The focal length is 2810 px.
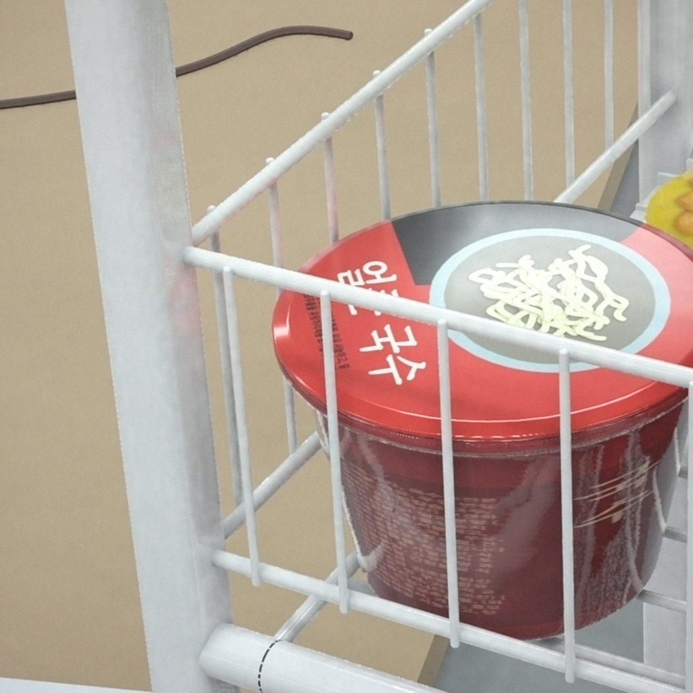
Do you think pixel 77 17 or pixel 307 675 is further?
pixel 307 675

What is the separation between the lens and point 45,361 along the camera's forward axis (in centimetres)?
139.7

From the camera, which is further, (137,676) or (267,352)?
(267,352)

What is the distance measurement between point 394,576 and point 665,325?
80mm

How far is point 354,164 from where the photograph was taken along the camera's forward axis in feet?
5.108

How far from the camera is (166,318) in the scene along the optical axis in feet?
1.869

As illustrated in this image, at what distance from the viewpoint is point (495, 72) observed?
1.644 metres

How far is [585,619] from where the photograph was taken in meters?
0.606

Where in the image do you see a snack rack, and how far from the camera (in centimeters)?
[139,140], 54.8 centimeters

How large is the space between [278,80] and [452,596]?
1.100 meters

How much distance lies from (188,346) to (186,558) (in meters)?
0.050

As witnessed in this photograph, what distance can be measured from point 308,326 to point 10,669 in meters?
0.620

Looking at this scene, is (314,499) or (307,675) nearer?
(307,675)

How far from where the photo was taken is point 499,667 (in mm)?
1203

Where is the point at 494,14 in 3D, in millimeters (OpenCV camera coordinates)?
(90, -202, 1713)

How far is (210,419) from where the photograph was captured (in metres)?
0.594

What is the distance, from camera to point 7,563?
1.252m

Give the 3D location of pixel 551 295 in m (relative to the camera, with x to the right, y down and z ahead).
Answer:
(0.044, -0.011, 0.602)
